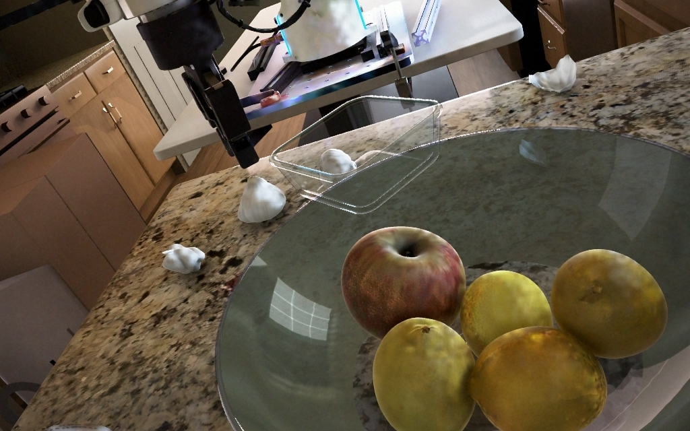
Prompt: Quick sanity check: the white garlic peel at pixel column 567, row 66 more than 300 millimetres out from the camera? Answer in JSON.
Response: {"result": true}

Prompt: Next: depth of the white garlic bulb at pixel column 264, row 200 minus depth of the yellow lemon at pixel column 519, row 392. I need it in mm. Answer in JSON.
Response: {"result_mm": 348}

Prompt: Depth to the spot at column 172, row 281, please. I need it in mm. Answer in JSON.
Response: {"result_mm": 608}

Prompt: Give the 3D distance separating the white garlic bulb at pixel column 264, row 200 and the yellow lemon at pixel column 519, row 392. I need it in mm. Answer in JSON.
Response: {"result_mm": 405}

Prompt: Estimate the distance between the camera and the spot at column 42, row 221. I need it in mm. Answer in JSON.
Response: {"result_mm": 1558}

